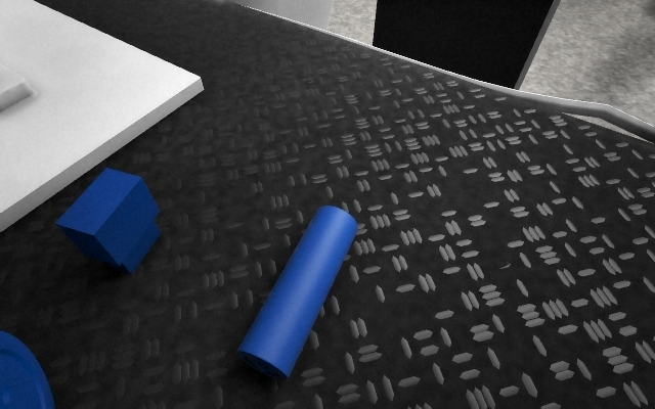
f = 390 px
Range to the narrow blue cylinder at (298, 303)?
4.0 inches
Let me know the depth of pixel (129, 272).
4.8 inches
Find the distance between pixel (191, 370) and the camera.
4.1 inches
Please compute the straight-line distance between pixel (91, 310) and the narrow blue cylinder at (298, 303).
2.5 inches
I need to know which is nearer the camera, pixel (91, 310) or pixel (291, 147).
pixel (91, 310)
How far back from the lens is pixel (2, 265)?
4.9 inches
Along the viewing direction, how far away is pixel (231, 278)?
4.8 inches
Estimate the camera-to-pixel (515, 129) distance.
6.6 inches
